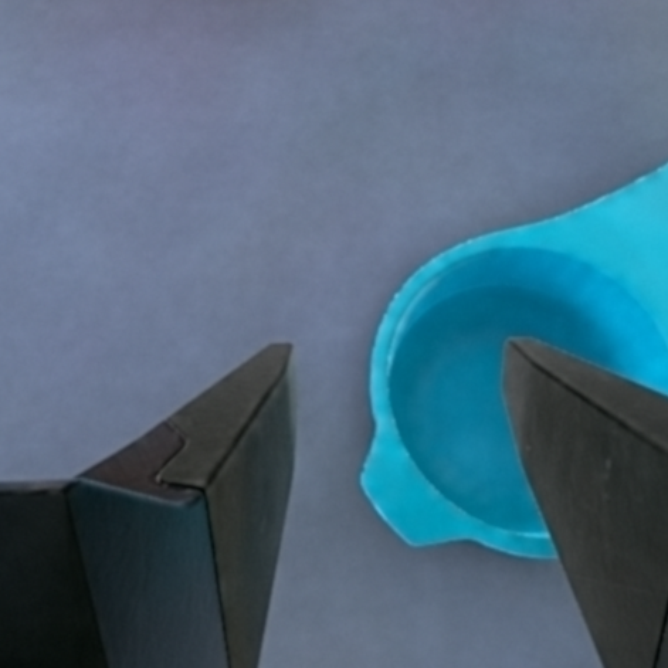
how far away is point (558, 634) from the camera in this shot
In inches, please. The depth is 6.0 in.
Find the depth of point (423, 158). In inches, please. It's about 7.4 in away.
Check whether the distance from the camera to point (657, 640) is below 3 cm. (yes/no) no
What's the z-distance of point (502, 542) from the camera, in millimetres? I'd say 124 mm.
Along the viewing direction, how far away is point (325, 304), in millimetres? I'd say 176 mm.
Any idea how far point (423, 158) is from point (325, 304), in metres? Somewhere around 0.053 m.
